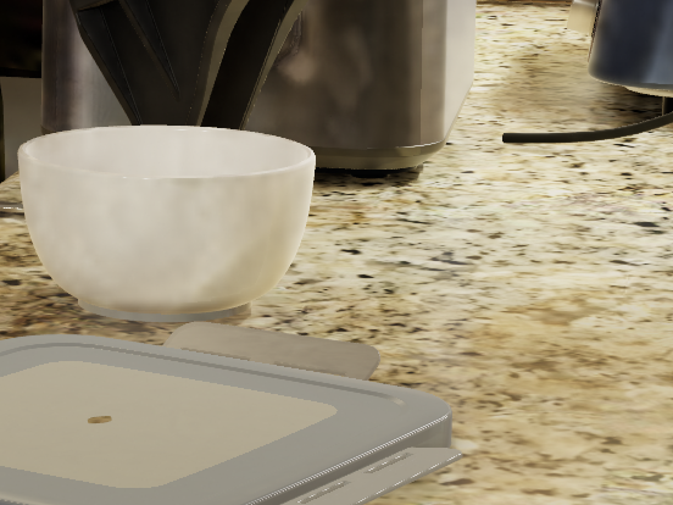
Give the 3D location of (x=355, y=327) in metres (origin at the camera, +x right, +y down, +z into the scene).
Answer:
(0.007, 0.027, 1.072)

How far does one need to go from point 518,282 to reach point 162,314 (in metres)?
0.155

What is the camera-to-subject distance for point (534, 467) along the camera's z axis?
89.9cm

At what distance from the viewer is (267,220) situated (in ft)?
3.472

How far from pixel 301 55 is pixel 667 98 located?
0.906ft

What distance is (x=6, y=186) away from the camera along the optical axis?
1.324m

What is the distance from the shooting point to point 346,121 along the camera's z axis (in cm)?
133.1

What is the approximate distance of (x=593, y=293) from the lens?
1135mm

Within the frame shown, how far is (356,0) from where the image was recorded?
132.0 cm

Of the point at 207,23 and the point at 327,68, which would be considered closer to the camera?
the point at 207,23

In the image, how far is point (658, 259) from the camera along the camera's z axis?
1199 millimetres

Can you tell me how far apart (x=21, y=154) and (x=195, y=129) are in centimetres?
8.8

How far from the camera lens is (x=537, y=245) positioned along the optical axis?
4.001 feet

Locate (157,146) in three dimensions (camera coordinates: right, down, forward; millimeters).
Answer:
(-68, -40, 1140)

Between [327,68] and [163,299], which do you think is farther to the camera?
[327,68]

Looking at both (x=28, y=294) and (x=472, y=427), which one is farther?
(x=28, y=294)

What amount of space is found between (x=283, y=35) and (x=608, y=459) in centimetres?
35.5
